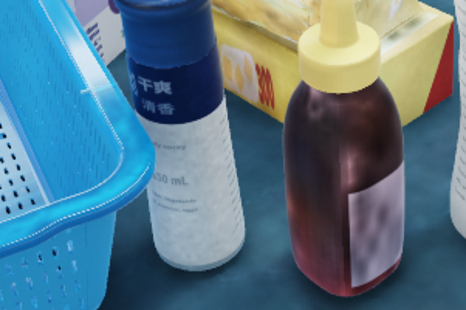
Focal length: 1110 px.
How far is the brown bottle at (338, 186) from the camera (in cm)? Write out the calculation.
Real size ~ 6.2 cm
Endpoints: (285, 189), (405, 184)
Size in pixels = sqrt((405 - 285)**2 + (189 - 184)**2) = 120 px
Distance = focal length * real size / size in pixels = 1110 * 6.2 / 120 = 57.4 cm
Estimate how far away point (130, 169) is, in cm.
53.1
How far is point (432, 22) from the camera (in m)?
0.696
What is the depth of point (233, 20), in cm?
71.5
